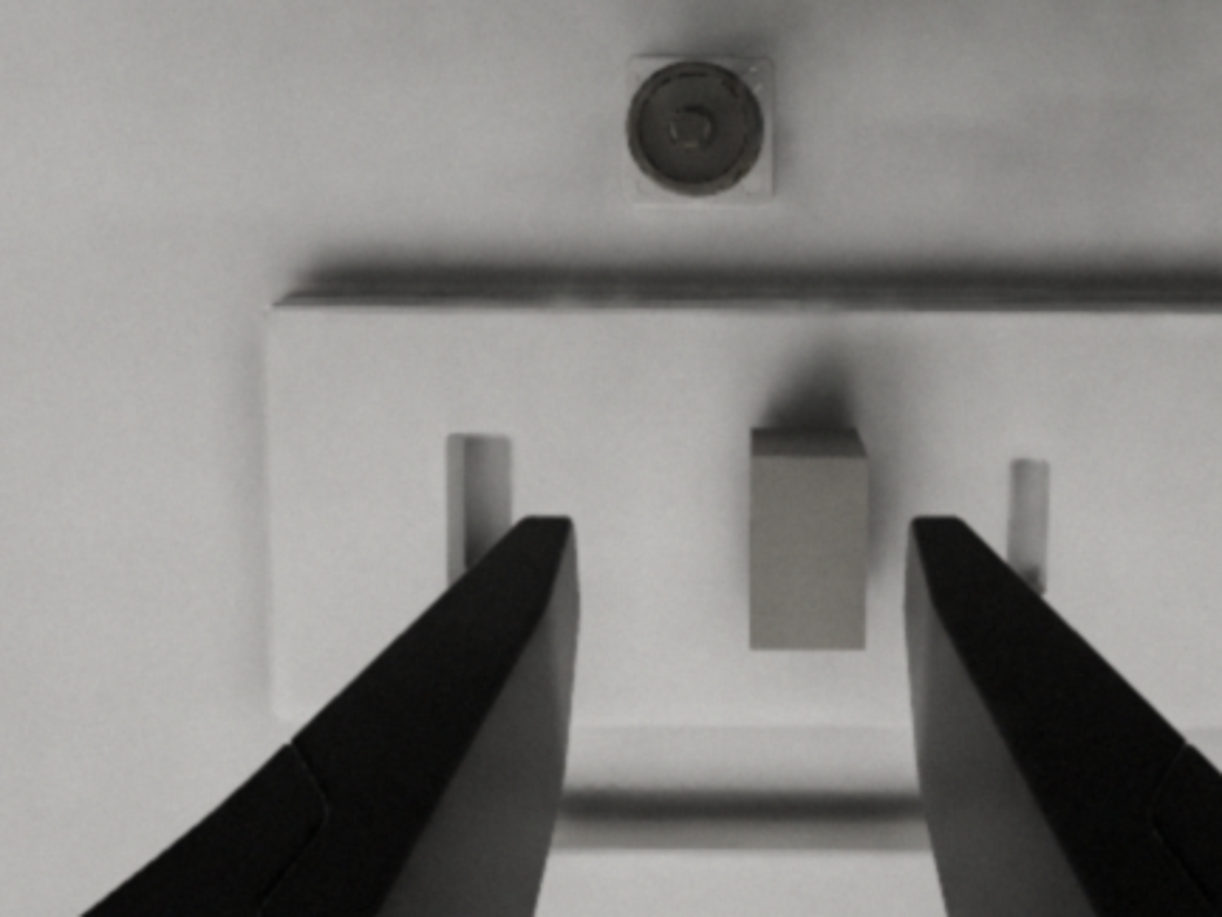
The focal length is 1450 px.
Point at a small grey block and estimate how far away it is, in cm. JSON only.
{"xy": [827, 491], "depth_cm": 15.2}
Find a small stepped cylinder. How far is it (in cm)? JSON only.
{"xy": [677, 131], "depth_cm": 13.9}
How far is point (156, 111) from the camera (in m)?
0.172
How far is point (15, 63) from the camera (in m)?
0.172
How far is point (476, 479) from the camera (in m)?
0.179
